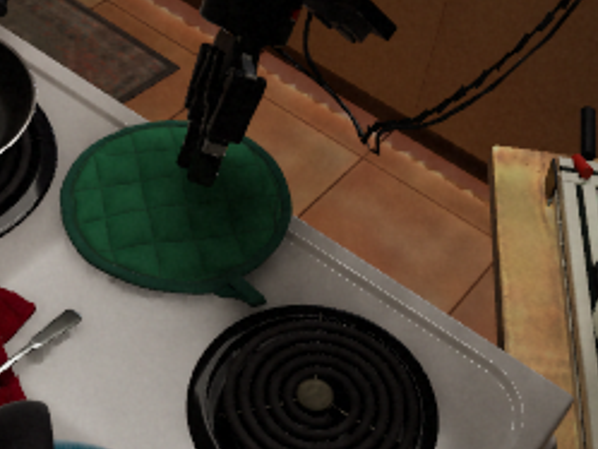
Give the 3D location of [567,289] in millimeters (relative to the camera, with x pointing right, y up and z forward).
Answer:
(288, -70, 1196)

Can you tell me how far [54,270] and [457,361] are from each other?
13.14 inches

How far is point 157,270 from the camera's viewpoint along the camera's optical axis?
0.94 meters

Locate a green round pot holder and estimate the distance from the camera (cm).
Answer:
(104,205), 96.8 cm

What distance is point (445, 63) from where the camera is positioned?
7.108 feet

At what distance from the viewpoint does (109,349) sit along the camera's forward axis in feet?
2.91

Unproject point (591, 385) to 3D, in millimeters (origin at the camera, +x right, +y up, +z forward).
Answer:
(285, -157, 1087)

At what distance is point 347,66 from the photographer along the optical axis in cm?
233.1

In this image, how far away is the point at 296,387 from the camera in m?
0.88

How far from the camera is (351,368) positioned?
89.2 cm

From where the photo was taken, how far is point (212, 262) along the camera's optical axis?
3.108ft

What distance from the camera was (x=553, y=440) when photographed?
3.088ft
